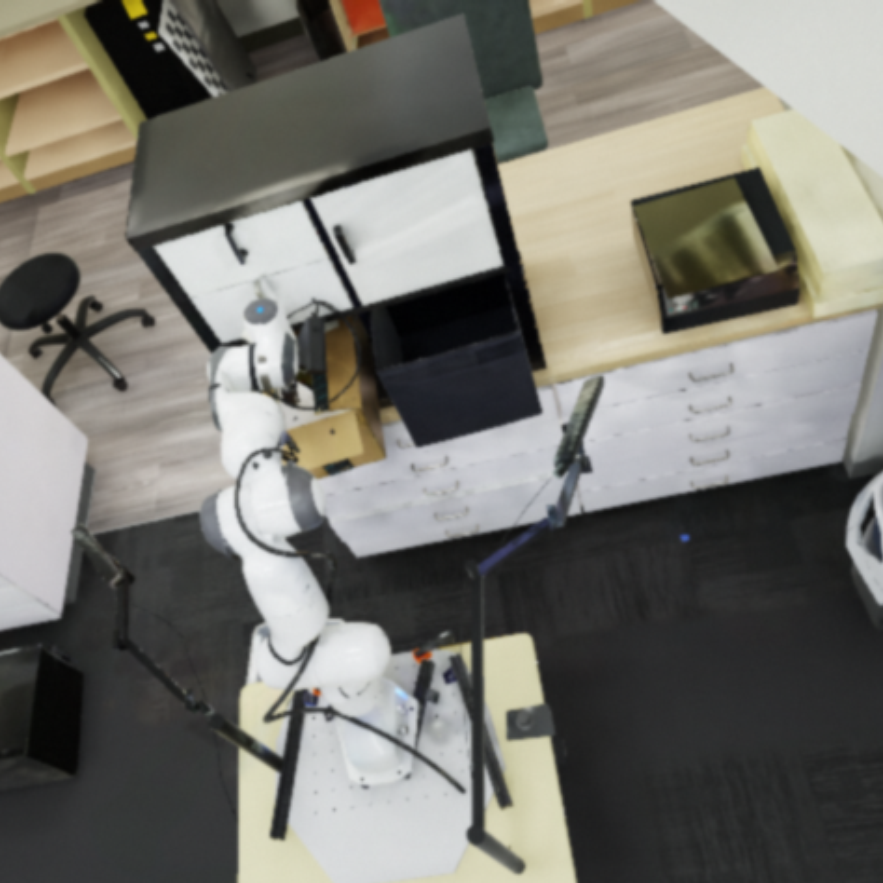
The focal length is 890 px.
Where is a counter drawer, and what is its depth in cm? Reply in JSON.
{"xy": [800, 351], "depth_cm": 221.9}
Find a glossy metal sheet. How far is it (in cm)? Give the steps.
Location: (729, 252)
Endpoints: (650, 254), (756, 224)
Size in the image = √((756 - 650)² + (254 - 224)²) = 110 px
True size ≈ 24.7 cm
Depth = focal length · true size / size in the image = 890 · 24.7 / 110 = 199.8 cm
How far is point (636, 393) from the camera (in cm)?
233.4
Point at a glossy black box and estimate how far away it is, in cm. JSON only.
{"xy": [34, 697], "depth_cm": 291.7}
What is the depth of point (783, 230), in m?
2.09
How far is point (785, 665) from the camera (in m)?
2.53
